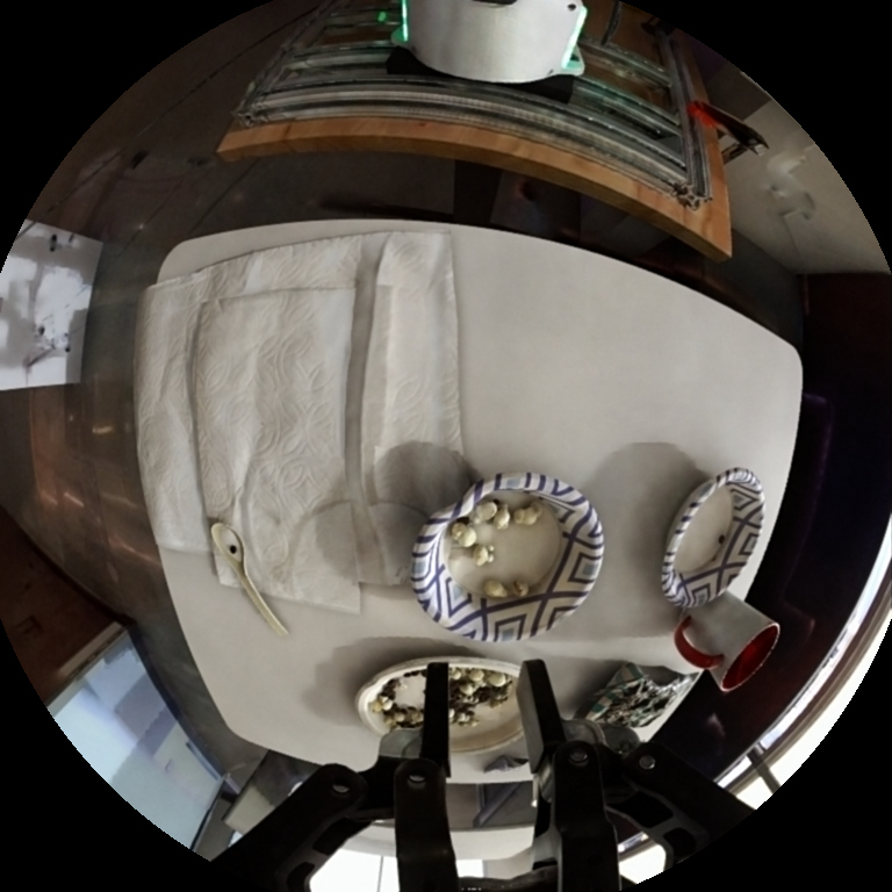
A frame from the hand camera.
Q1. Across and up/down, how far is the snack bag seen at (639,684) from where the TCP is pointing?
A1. Right: 20.5 centimeters, then down: 22.0 centimeters.

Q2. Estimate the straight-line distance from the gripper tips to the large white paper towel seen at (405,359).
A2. 20.3 centimeters.

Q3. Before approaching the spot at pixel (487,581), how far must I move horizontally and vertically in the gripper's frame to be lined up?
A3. Right: 2.3 centimeters, then down: 7.6 centimeters.

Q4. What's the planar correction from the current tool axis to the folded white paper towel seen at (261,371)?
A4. Left: 16.3 centimeters, then up: 10.6 centimeters.

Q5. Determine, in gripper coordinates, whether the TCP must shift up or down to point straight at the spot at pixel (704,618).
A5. Down.

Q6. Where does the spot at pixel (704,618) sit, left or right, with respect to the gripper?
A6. Right.

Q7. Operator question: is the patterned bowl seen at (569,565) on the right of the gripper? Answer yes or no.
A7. Yes.

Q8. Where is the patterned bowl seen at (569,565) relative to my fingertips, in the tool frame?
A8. Right: 9.1 centimeters, then down: 5.5 centimeters, then forward: 14.7 centimeters.

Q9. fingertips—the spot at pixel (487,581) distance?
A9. 17.7 centimeters.

